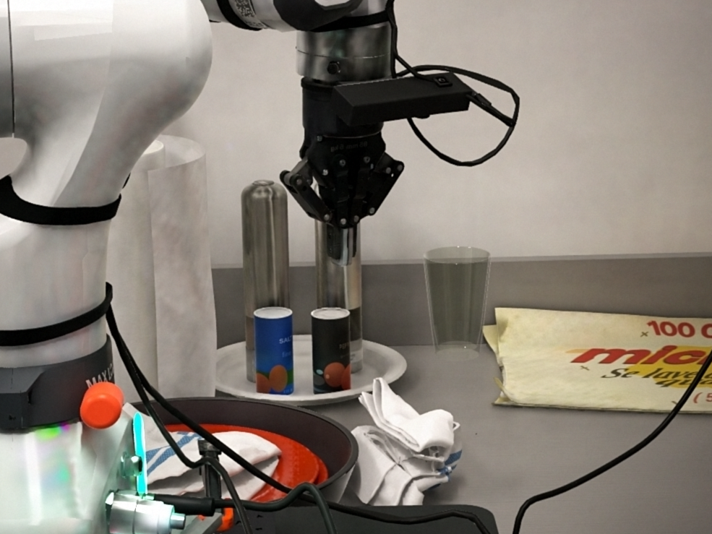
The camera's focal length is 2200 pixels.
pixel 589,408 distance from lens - 229 centimetres
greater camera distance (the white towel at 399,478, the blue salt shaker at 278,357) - The blue salt shaker
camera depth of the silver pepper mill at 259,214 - 233 centimetres
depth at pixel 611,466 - 168 centimetres
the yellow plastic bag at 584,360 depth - 244 centimetres
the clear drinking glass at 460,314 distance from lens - 244 centimetres
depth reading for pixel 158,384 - 221 centimetres
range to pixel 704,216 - 251 centimetres
